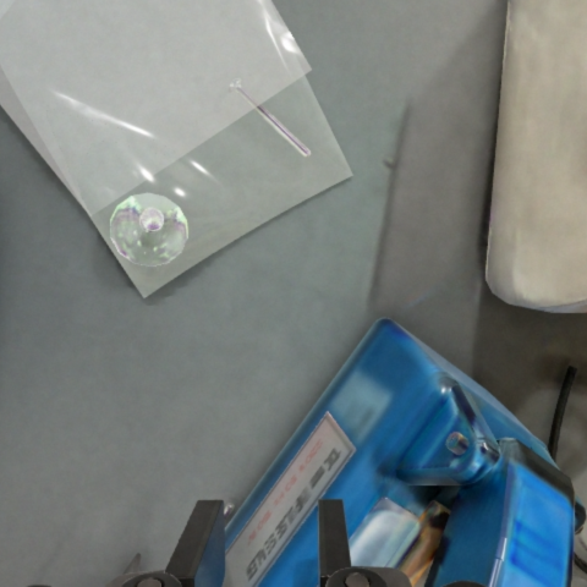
Q1. Identify whether the end effector should move up or down in the wrist image to point at the clear bag seen at x=235, y=184.
A1. up

Q2. Relative to the hand, does the clear bag seen at x=235, y=184 fall on the left or right?
A2. left

Q3. What is the Euclidean distance from the gripper fingertips to the surface at x=347, y=372? Answer in cm.
A3. around 11.4cm

Q4. Please report the left/right offset of the surface at x=446, y=467 from the gripper. Answer in cm.
A4. 5.3cm to the right

Q5. Find the left/right offset of the surface at x=389, y=471 relative to the tips of the gripper. Answer in cm.
A5. 3.8cm to the right

Q6. How far up or down in the gripper frame must the TCP shift to be aligned with the surface at x=446, y=467? Answer in cm.
A6. 0.7cm up

